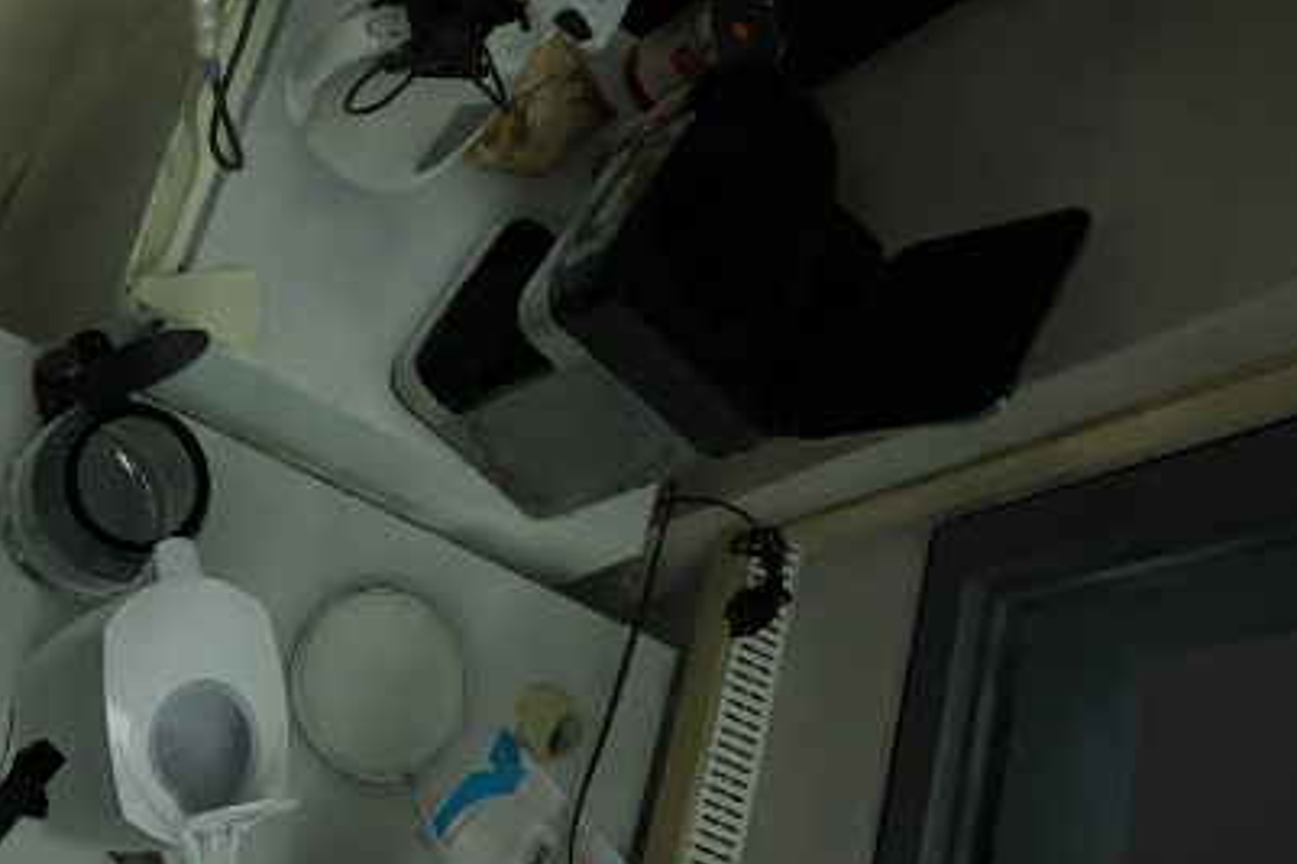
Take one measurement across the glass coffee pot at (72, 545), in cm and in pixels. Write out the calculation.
True size ≈ 21.4 cm
Edges: (103, 330), (103, 597)
Size in pixels = 597 - 330 = 267 px
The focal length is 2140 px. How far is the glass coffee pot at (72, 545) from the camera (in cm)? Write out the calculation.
Distance = focal length * true size / size in pixels = 2140 * 21.4 / 267 = 171.5 cm
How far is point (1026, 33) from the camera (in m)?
1.820
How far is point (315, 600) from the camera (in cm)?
186.8
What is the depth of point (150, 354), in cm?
161.2
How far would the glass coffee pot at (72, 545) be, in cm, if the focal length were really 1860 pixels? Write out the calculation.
Distance = focal length * true size / size in pixels = 1860 * 21.4 / 267 = 149.1 cm
